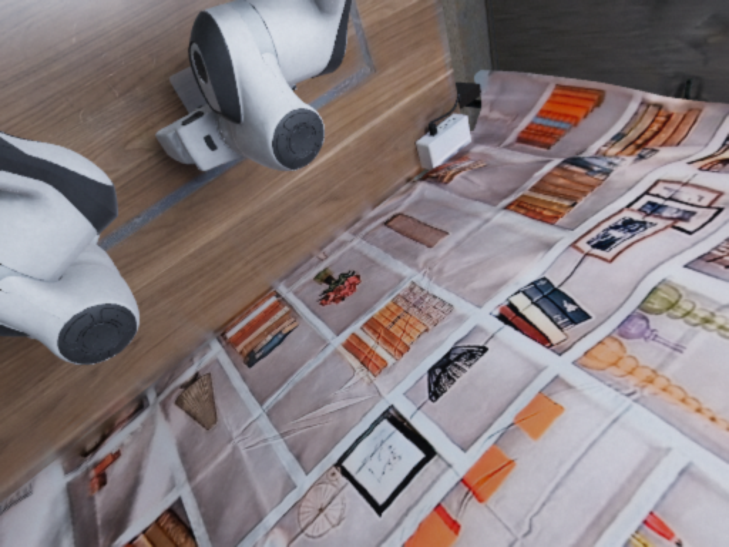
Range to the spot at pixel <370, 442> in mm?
About 586 mm
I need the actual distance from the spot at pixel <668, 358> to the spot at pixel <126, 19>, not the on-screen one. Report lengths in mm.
About 842 mm
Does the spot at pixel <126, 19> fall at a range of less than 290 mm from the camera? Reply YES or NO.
NO
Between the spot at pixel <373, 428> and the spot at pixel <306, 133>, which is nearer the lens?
The spot at pixel <306, 133>
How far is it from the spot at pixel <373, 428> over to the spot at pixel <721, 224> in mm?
About 618 mm
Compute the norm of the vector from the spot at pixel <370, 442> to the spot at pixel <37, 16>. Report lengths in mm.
About 701 mm
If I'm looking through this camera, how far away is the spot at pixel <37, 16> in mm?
About 519 mm
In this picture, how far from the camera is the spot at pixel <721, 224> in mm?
About 644 mm
